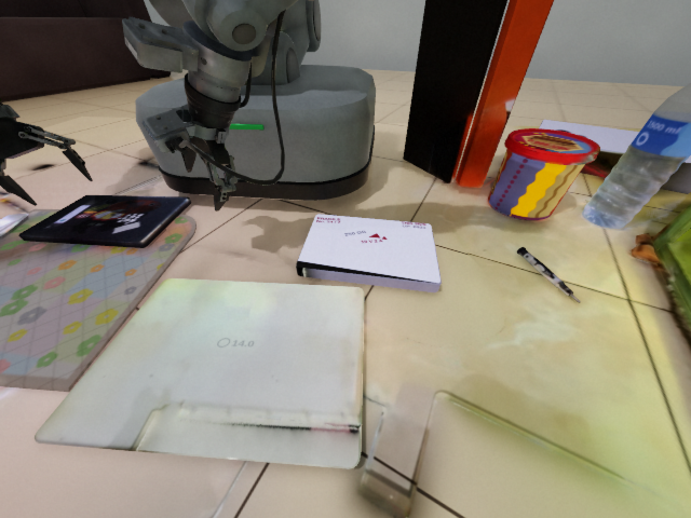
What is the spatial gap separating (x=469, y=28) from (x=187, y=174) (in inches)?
28.74

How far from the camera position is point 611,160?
2.456 feet

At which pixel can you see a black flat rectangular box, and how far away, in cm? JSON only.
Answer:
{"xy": [145, 216], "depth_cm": 61.2}

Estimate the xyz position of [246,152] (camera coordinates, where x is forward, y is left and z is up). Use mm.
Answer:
(554, 217, 234)

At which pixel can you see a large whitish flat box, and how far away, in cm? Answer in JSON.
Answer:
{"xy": [218, 339], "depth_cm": 36.6}

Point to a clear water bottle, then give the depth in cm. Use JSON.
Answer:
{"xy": [650, 169], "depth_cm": 49.3}

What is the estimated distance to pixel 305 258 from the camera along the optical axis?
489mm

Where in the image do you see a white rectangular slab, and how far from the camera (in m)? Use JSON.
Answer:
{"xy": [341, 254], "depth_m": 0.496}

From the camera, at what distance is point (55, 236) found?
0.56m

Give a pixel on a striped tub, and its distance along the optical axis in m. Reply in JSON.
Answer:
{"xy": [541, 178], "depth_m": 0.547}

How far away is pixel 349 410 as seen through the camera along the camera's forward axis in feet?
0.97

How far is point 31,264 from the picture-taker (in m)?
0.52

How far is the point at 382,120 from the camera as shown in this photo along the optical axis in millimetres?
1275

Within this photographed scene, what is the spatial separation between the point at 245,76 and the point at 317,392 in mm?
413

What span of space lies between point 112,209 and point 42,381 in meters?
0.45

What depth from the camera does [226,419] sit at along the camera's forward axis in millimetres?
290

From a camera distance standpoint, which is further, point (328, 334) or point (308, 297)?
point (308, 297)

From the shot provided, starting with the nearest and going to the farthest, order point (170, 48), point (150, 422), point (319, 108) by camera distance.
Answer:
point (170, 48), point (150, 422), point (319, 108)

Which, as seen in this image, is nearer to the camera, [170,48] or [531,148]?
[170,48]

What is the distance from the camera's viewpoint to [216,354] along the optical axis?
349 mm

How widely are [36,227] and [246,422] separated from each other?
2.364 feet

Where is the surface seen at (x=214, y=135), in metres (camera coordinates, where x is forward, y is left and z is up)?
(0.369, 0.192, 0.181)
